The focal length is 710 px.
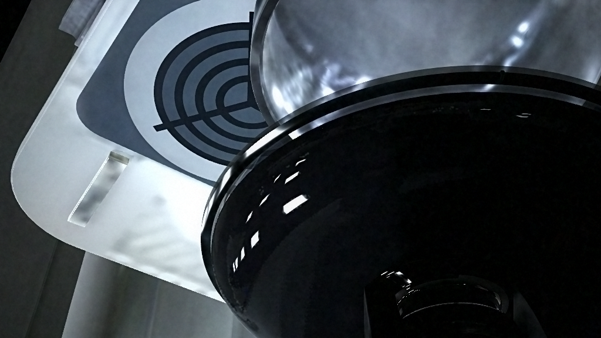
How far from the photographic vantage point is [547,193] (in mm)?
143

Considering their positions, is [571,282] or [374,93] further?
[571,282]

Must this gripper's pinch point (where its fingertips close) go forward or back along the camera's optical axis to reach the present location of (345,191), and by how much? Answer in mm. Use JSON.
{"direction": "back", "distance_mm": 25}

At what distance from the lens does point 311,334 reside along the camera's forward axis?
184 millimetres

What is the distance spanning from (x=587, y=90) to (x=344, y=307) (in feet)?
0.245

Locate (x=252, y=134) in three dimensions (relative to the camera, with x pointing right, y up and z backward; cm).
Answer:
(-2.3, 1.7, -34.7)

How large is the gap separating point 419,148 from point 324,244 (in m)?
0.033

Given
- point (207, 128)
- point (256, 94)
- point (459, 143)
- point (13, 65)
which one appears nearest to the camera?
point (459, 143)

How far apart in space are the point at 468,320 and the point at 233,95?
0.200 m

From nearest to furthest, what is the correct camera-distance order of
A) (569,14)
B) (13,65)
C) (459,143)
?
(459,143)
(569,14)
(13,65)

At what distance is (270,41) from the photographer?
0.266m

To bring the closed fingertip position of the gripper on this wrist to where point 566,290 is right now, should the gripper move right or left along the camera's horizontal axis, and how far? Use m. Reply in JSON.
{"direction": "right", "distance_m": 0.027}

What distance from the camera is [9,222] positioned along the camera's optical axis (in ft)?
2.169

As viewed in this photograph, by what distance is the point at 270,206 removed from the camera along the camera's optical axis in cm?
15.2

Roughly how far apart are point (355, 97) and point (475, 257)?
0.046 meters

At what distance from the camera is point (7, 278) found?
2.067ft

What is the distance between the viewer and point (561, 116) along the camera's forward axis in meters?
0.137

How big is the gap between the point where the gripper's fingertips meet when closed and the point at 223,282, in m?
0.056

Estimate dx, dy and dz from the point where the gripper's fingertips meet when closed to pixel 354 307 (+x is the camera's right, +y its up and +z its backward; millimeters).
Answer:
(-22, 3, -3)

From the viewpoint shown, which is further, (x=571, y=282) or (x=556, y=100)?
(x=571, y=282)

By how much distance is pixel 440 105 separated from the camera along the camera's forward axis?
0.137 meters

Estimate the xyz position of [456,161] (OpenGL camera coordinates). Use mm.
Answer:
(30, 2, -138)

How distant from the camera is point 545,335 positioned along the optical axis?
0.461 ft

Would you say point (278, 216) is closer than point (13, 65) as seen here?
Yes

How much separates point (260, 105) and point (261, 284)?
9.6 cm

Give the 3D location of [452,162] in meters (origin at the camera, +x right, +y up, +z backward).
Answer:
(0.029, 0.001, -0.138)
